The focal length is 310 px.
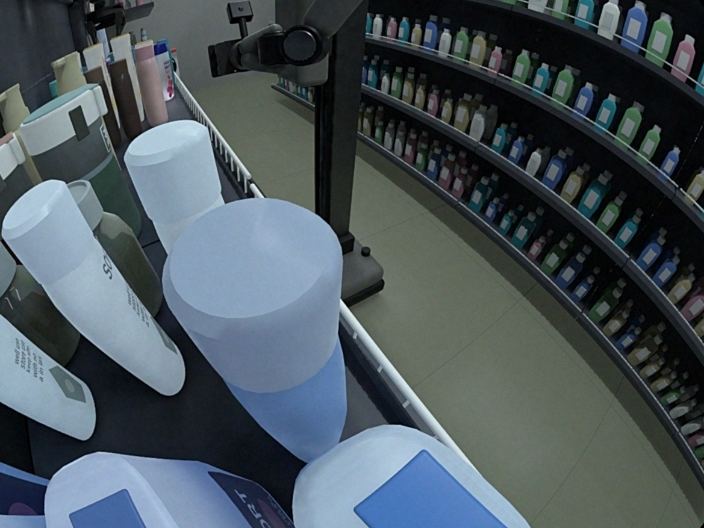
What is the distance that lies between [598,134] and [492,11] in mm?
940

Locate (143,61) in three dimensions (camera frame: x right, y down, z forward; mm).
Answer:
(-389, -386, 396)

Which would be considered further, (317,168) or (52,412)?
(317,168)

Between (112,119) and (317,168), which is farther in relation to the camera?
(317,168)

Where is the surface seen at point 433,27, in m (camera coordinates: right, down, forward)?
(0.449, -1.262, 1.271)

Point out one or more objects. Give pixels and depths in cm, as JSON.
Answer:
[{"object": "white bottle", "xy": [29, 385], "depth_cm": 10.2}]

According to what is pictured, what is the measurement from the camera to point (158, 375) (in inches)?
6.45

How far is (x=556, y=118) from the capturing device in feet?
3.93

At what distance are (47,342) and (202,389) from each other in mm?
147

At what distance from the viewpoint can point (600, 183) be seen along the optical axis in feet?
3.15

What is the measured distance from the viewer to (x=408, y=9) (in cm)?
156.3

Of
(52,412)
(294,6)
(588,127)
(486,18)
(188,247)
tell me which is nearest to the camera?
(188,247)

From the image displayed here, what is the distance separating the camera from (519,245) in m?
1.46

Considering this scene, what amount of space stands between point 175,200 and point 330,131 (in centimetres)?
88.1

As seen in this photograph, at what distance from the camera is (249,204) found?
70 mm

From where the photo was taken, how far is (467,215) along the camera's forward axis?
162.2cm

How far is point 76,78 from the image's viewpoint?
0.23 m

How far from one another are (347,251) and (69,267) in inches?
48.70
